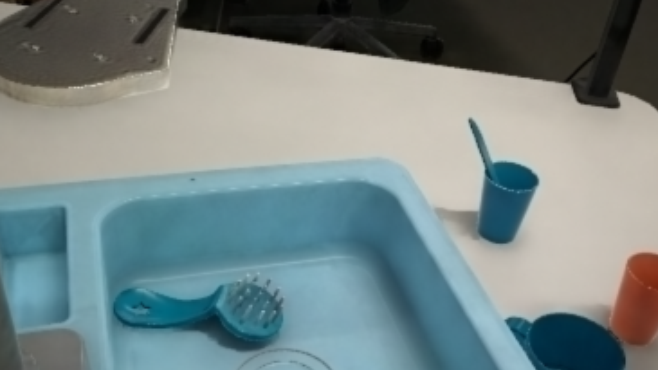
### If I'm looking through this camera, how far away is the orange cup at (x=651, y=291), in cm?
46.6

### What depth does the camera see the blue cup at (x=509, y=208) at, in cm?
55.4

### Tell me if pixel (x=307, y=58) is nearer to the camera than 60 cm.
no

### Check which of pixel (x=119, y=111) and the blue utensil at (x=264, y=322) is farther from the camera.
pixel (x=119, y=111)

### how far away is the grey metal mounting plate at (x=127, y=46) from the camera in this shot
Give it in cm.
75.8

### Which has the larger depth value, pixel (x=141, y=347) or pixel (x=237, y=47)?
pixel (x=237, y=47)

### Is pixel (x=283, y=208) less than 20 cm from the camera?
no

